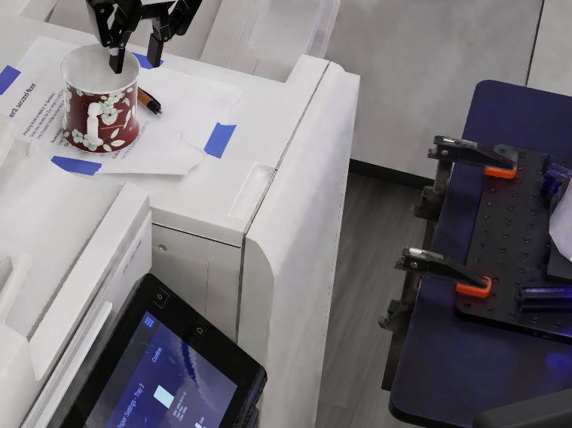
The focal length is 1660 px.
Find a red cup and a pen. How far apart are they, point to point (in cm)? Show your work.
Red cup: pixel (114, 128), depth ≈ 193.3 cm
Pen: pixel (151, 102), depth ≈ 200.6 cm
Gap in the image plane ≈ 5.3 cm
Depth gap = 200.6 - 193.3 = 7.3 cm
Straight-line distance = √(gap in the image plane² + depth gap²) = √(5.3² + 7.3²) = 9.0 cm
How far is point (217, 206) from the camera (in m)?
1.898
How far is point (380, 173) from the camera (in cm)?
343.4
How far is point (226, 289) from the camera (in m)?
1.941
